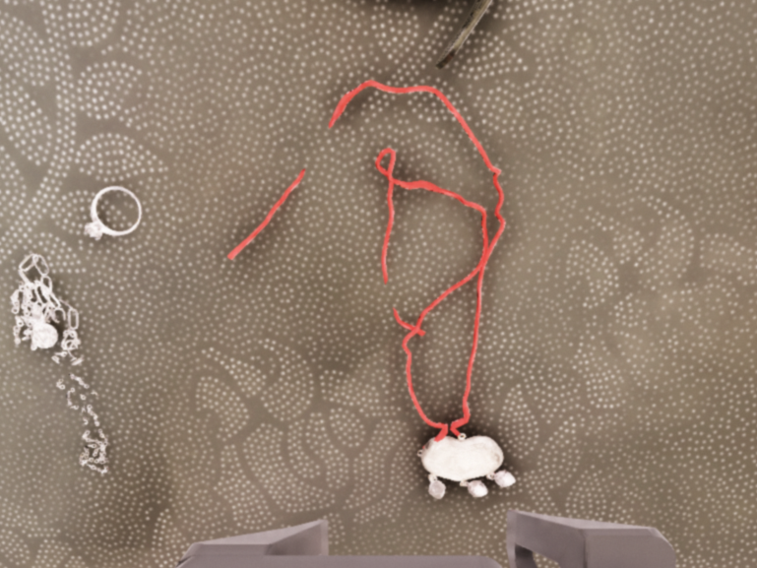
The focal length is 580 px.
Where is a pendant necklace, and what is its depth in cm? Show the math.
Location: (449, 457)
Endpoints: (431, 439), (512, 484)
Size in the image = sqrt((512 - 431)**2 + (484 - 439)**2) = 93 px
Actual size ~ 4.2 cm
Distance = focal length * actual size / size in the image = 580 * 4.2 / 93 = 26.2 cm
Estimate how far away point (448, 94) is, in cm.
22.3
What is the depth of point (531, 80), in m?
0.222
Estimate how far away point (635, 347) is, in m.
0.246
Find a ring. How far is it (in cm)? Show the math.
Location: (95, 227)
Endpoints: (90, 215), (140, 206)
Size in the image = sqrt((140 - 90)**2 + (215 - 206)**2) = 51 px
Actual size ~ 2.0 cm
Distance = focal length * actual size / size in the image = 580 * 2.0 / 51 = 22.7 cm
